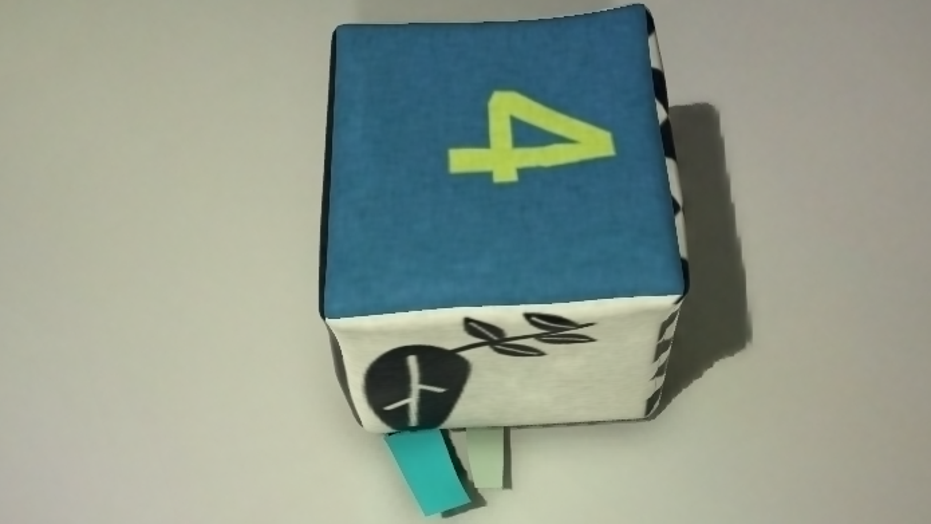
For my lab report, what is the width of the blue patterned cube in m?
0.080
